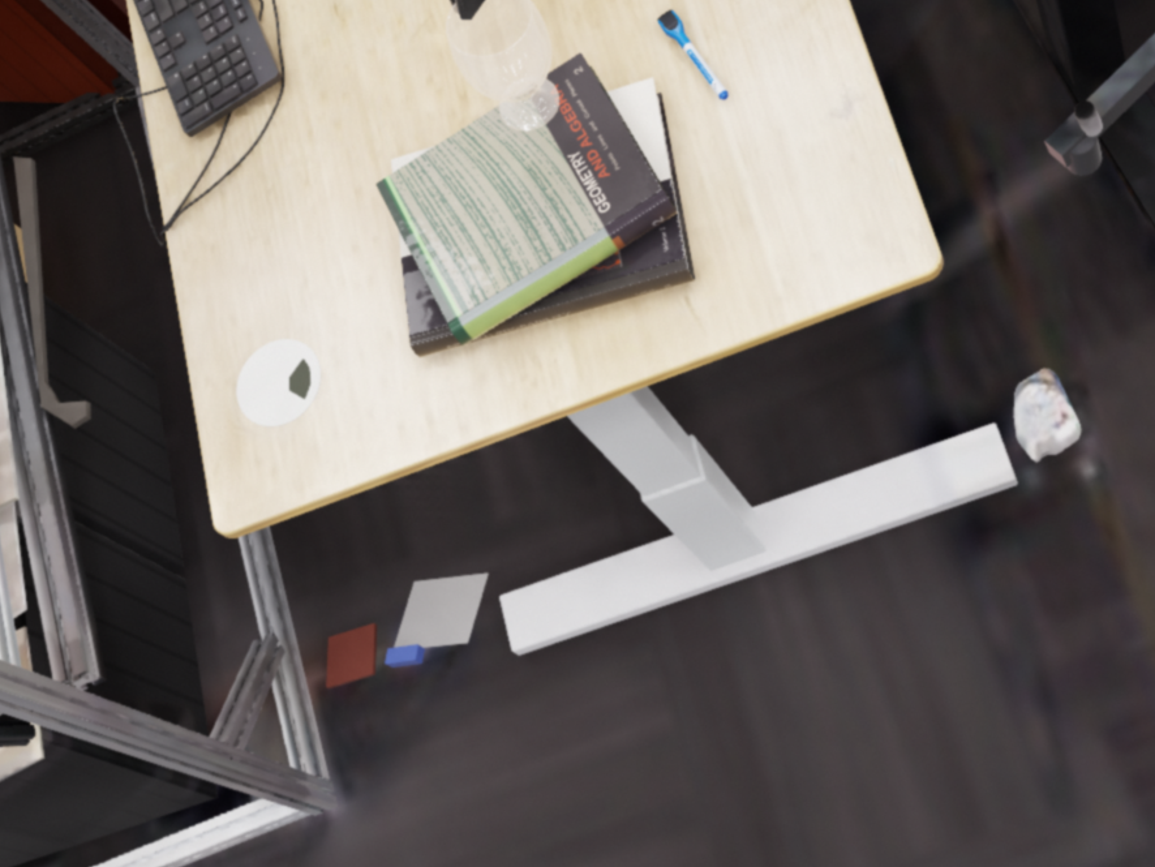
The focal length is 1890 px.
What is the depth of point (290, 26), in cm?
204.1
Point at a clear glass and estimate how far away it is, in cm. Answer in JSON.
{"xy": [510, 50], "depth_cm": 162.4}
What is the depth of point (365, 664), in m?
2.58
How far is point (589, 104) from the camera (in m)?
1.81
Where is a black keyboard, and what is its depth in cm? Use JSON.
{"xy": [175, 9], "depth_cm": 207.1}
